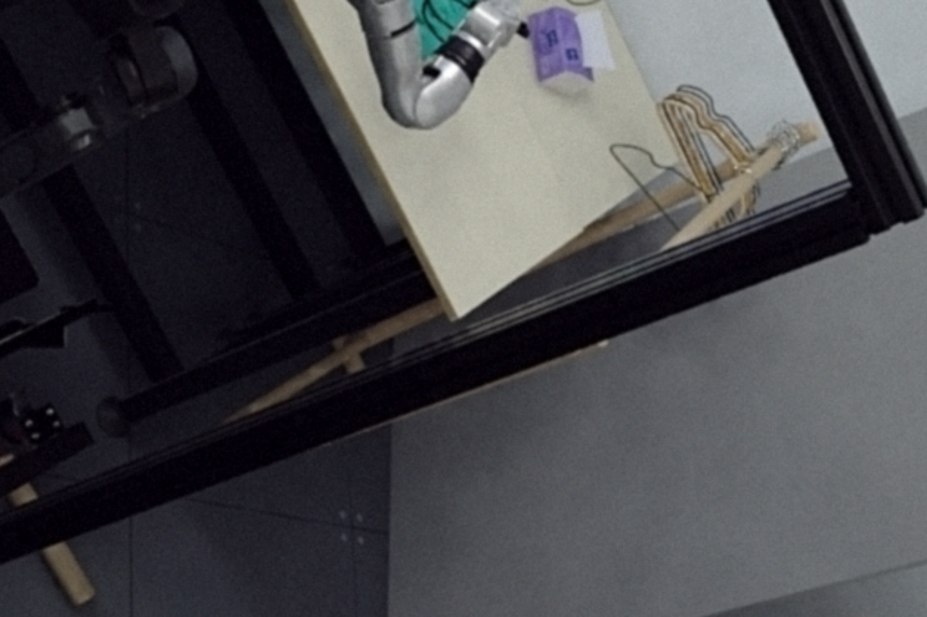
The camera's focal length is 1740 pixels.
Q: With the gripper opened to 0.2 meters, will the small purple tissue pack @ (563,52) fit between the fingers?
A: yes
